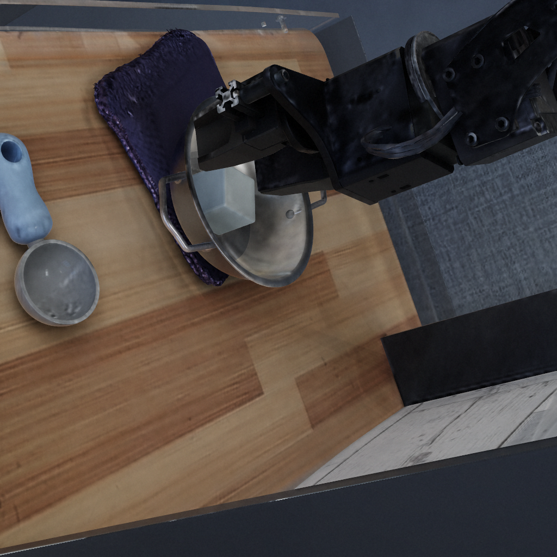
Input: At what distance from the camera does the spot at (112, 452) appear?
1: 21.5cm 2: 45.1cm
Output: 2
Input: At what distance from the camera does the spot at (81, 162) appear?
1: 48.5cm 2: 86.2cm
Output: 1
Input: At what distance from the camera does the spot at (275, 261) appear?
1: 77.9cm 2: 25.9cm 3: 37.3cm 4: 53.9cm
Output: 4
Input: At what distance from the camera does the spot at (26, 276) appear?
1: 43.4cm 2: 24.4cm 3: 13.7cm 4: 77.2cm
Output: 1
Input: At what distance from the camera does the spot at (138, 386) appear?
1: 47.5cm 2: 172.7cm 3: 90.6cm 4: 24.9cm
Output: 1
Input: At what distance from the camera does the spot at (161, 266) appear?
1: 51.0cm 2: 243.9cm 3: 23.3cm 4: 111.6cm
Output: 1
